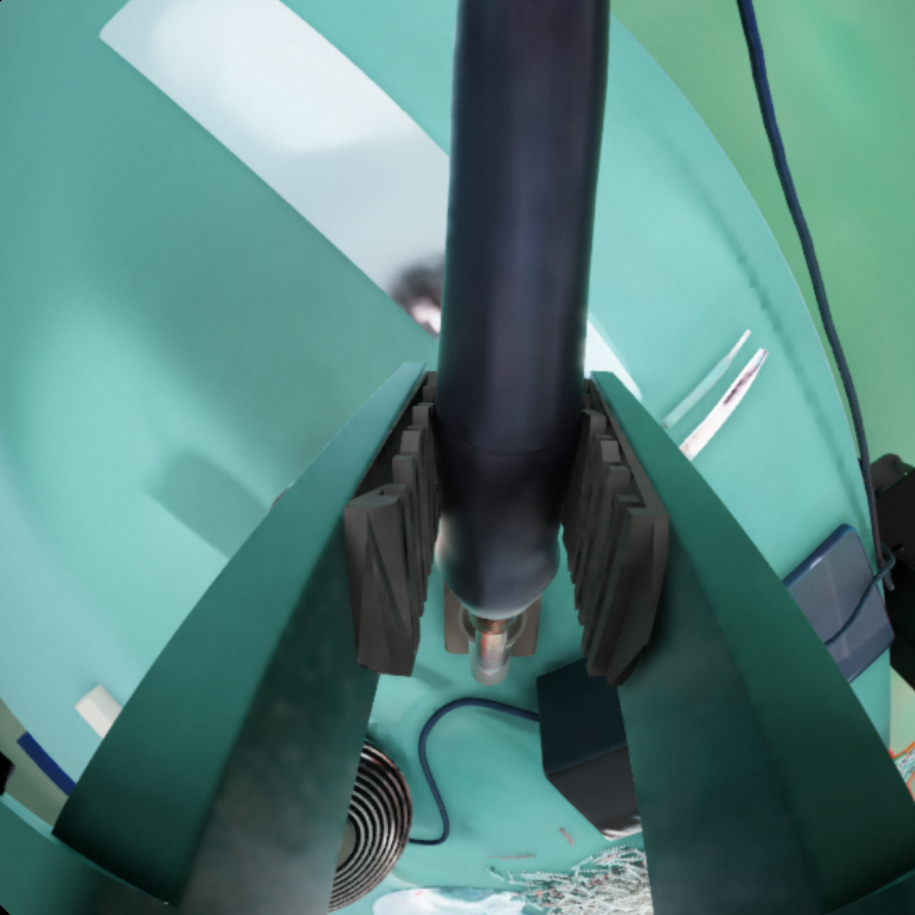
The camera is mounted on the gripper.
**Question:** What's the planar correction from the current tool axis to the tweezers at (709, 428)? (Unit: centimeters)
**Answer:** Right 11.8 centimeters, then down 6.6 centimeters

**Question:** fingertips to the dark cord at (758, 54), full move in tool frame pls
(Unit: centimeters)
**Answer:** Right 8.6 centimeters, then up 11.1 centimeters, then forward 7.6 centimeters

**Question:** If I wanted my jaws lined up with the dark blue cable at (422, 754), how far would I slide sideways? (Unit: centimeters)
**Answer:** Left 6.5 centimeters

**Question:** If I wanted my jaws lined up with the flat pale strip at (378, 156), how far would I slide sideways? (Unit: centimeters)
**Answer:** Left 7.1 centimeters

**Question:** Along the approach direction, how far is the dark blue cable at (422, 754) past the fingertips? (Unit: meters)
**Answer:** 0.099 meters

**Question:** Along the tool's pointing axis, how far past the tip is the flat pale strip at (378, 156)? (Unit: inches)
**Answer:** 7.5 inches

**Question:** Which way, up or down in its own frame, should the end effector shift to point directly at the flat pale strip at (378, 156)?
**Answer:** Up

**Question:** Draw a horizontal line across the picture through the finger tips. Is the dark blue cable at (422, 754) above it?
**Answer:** No

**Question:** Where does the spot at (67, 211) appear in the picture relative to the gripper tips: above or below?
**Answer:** Above

